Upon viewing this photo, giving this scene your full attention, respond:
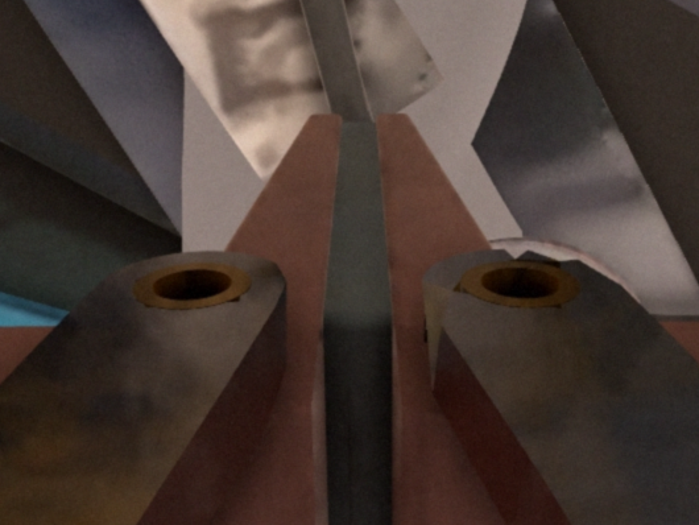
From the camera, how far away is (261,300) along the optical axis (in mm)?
42

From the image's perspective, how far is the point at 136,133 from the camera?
0.147 m

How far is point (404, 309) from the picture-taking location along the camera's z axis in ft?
0.171

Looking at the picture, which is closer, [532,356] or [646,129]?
[532,356]

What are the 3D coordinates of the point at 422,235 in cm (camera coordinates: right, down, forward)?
(0.6, -0.2, 6.4)

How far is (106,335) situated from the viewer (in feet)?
0.125

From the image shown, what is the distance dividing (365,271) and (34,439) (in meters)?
0.033

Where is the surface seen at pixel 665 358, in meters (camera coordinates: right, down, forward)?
(0.013, 0.004, 0.035)

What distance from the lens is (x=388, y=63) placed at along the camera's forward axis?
0.137m

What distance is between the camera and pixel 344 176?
0.083 m

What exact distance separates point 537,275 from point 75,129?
123mm

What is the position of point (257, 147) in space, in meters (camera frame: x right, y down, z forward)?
(-0.016, -0.020, 0.143)

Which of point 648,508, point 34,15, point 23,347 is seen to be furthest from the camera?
point 34,15

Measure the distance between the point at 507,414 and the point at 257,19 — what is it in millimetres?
114

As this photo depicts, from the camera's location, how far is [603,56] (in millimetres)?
141

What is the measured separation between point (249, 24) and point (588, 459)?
0.386 ft

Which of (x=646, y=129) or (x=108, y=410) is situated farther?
(x=646, y=129)

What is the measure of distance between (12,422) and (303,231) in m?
0.036

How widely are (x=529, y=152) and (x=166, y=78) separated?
6.4cm

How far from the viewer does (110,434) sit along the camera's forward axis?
3.1cm

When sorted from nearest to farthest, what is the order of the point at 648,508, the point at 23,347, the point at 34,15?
1. the point at 648,508
2. the point at 23,347
3. the point at 34,15

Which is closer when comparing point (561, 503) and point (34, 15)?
point (561, 503)

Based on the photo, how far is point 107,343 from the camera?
3.7cm
